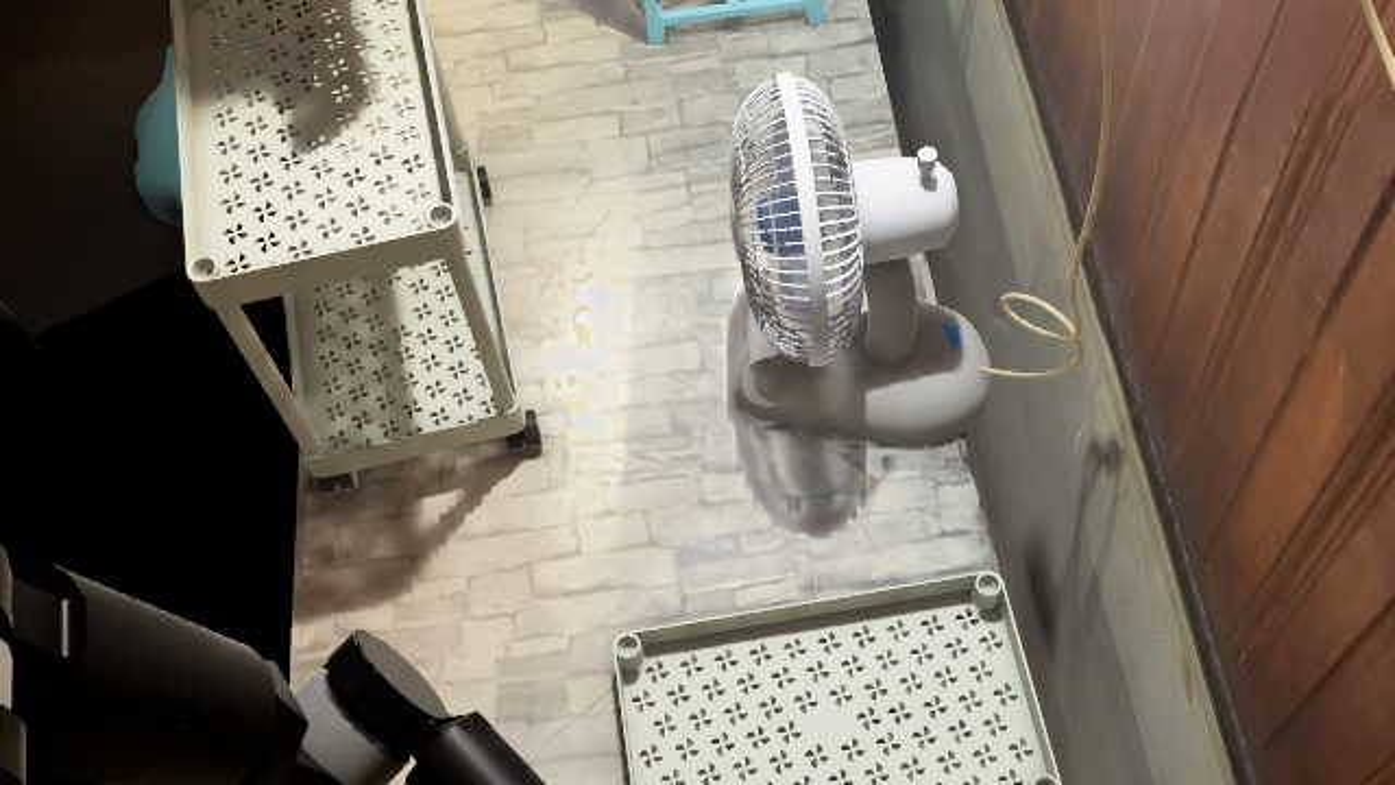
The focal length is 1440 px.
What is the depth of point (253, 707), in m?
0.652
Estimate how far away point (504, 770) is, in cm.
72.7
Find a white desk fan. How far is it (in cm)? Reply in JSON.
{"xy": [933, 367], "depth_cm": 102.2}
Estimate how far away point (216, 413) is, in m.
1.356
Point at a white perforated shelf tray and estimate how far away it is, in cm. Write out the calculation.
Pixel: (707, 633)
Endpoints: (623, 730), (1030, 676)
Size in pixels = √((1030 - 623)² + (730 - 676)²) = 411 px
True size ≈ 26.9 cm
Distance = focal length · true size / size in pixels = 1440 · 26.9 / 411 = 94.2 cm
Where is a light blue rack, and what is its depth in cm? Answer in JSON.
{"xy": [652, 16], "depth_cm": 122.4}
